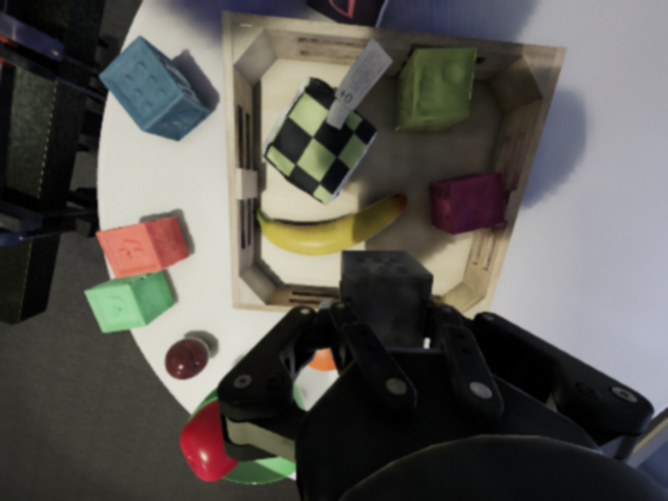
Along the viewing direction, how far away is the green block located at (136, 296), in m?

0.268 meters

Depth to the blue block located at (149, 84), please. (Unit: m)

0.209 meters

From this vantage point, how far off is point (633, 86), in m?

0.253 meters

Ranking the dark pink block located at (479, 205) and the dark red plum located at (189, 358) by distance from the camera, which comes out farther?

The dark red plum

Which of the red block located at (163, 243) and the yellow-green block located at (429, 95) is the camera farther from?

The red block

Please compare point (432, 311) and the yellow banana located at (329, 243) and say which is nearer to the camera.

Point (432, 311)

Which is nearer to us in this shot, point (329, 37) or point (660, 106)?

Point (329, 37)

